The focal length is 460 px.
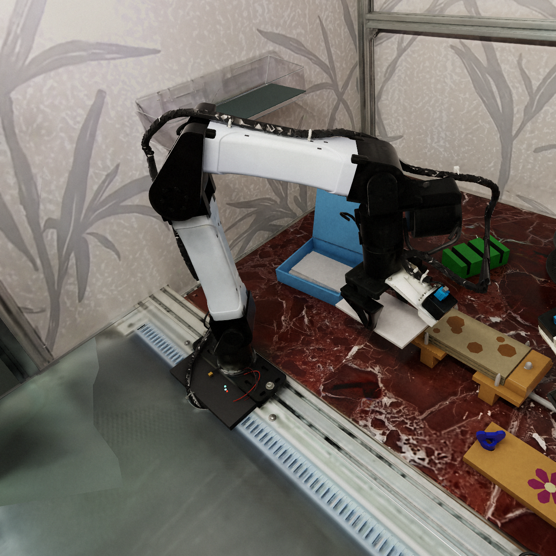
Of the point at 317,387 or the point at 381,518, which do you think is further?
the point at 317,387

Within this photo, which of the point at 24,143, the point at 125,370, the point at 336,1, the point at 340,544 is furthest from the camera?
the point at 336,1

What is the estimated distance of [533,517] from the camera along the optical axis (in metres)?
0.59

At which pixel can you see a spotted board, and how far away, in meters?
(464,332), 0.749 meters

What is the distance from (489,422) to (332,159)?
0.47m

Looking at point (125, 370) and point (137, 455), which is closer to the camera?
point (137, 455)

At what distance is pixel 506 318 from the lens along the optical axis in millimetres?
841

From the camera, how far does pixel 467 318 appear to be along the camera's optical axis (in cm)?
77.0

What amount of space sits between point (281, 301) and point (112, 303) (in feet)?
1.19

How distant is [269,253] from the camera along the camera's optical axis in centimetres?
110.0

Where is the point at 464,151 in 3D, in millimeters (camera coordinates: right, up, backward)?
(476, 322, -1164)

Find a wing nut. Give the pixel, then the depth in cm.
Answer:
[482, 436], 64.1 cm

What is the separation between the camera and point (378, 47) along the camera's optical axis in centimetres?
117.2

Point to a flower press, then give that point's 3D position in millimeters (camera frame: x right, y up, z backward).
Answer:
(524, 378), at (360, -146, -669)

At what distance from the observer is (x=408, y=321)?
27.96 inches

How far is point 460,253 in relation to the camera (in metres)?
0.94

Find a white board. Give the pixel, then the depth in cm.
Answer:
(334,277), 97.4 cm

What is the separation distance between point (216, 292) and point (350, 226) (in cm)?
41.1

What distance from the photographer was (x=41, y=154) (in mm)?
769

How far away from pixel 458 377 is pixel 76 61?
81.8cm

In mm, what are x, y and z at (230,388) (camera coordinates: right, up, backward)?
(-84, -192, -799)
